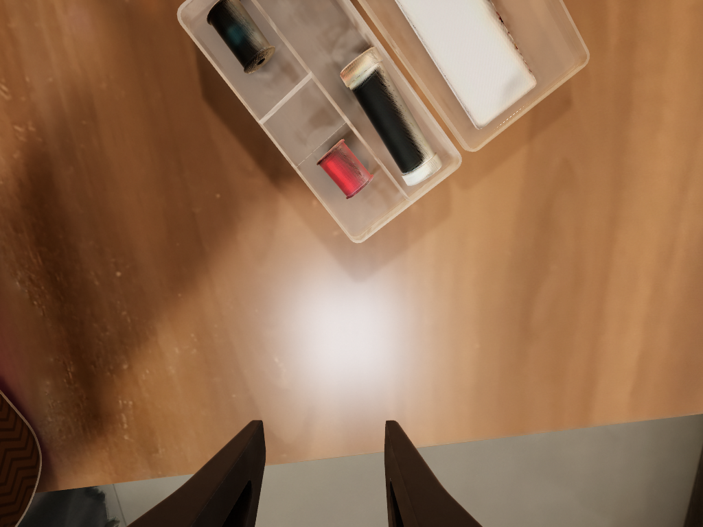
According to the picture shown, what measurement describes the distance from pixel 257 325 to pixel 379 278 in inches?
2.98

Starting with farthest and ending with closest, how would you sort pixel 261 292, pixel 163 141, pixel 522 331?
1. pixel 522 331
2. pixel 261 292
3. pixel 163 141

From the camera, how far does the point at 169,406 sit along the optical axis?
0.728ft

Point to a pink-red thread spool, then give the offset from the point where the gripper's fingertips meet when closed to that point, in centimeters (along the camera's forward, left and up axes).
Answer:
(336,165), offset (6.9, -0.1, 9.7)

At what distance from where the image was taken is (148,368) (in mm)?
214

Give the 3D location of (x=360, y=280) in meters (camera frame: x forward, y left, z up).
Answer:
(0.212, -0.005, -0.010)

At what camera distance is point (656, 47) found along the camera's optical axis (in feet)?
0.633

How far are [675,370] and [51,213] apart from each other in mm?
391

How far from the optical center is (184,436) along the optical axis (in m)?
0.228

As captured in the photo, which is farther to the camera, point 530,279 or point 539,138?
point 530,279

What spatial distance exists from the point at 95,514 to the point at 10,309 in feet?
4.240

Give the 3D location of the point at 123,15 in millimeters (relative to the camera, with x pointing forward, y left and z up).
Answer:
(166, 103, 112)

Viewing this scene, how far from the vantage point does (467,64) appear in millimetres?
177

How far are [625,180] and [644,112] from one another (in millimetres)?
36

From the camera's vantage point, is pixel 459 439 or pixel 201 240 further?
pixel 459 439

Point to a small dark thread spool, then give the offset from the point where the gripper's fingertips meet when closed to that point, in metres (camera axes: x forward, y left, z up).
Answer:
[246,39], offset (0.052, 0.037, 0.146)

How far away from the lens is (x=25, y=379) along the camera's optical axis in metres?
0.208

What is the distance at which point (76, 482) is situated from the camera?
0.230m

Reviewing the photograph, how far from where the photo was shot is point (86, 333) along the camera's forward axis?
205mm

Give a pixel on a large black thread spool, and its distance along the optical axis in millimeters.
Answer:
[360,71], 162 millimeters
